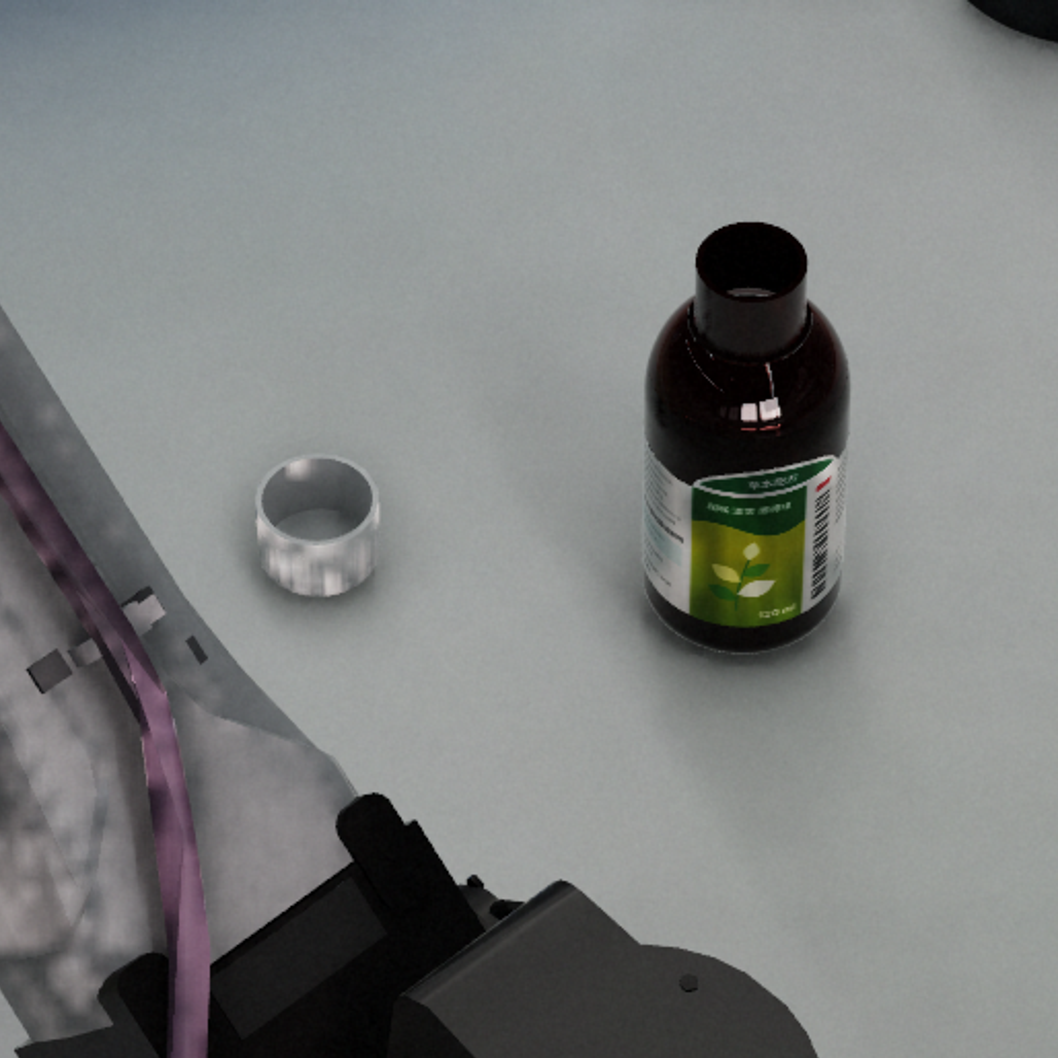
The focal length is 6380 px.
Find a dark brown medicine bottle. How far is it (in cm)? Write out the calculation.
Pixel: (729, 505)
Opposite edges: (642, 434), (849, 442)
Size in pixels = sqrt((849 - 642)^2 + (442 - 434)^2) = 207 px
True size ≈ 4.8 cm
Depth = focal length * true size / size in pixels = 6380 * 4.8 / 207 = 147.9 cm
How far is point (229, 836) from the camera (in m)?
1.11
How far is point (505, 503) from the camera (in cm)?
155.8
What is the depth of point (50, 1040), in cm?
113.4
